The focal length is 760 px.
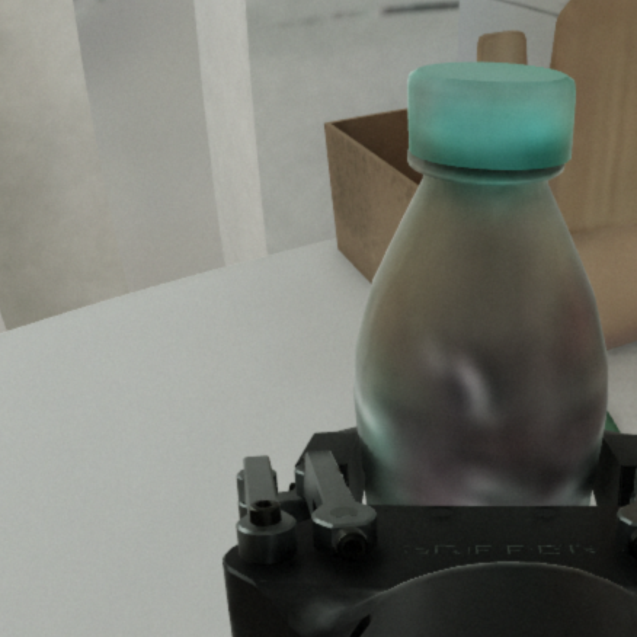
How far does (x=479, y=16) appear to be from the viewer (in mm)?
1869

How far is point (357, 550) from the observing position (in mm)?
118

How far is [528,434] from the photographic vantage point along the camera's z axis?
16.4 centimetres

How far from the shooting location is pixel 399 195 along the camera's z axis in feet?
1.601

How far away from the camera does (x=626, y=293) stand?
1.538 feet

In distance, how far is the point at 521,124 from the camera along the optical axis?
0.462 feet

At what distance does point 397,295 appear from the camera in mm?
168

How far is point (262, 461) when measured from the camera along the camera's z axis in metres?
0.153
